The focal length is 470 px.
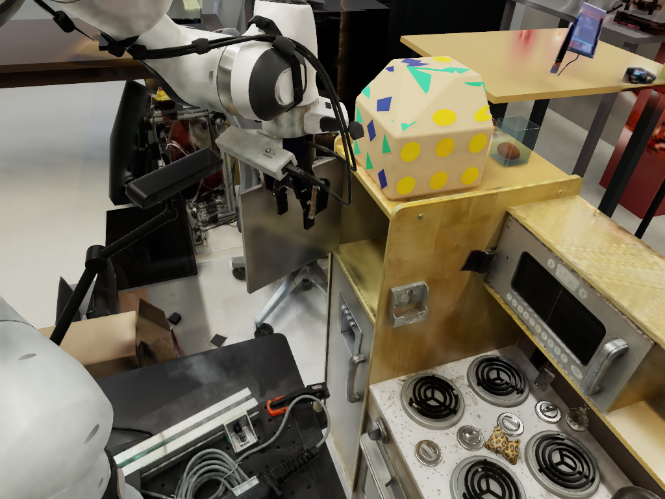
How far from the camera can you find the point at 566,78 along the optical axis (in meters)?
1.596

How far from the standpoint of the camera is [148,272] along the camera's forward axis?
2.122 metres

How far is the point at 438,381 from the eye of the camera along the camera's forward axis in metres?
1.035

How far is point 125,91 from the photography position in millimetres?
2361

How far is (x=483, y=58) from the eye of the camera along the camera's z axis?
1740mm

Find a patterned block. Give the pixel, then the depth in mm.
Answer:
(453, 125), 754 mm

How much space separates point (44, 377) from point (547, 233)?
28.39 inches

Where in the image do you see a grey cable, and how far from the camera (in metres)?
(189,482), 0.680 metres

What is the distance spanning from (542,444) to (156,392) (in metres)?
0.744

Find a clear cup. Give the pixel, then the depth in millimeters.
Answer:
(514,143), 878 millimeters

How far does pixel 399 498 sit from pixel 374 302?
1.339 ft

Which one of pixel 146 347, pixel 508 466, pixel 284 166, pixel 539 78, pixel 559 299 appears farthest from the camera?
pixel 539 78

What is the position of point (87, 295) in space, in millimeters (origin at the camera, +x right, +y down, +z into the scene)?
(-1036, 196, 2003)

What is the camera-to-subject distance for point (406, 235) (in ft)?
2.604

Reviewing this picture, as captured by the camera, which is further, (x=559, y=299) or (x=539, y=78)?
(x=539, y=78)

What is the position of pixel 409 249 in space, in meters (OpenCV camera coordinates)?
(0.132, -0.001, 0.816)

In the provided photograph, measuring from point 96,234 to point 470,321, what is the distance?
198.2cm

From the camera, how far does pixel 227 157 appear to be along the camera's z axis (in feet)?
7.510

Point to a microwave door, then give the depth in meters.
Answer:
[577, 340], 0.753 meters

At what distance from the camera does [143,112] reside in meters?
2.382

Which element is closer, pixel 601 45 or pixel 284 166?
pixel 284 166
